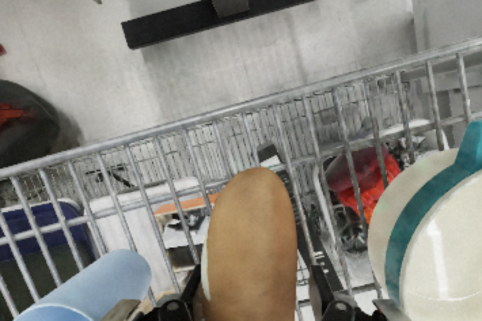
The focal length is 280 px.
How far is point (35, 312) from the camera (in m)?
0.146
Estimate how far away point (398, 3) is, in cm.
84.1
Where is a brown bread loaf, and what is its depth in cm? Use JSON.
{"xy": [239, 308], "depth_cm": 14.0}
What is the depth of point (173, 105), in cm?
89.2
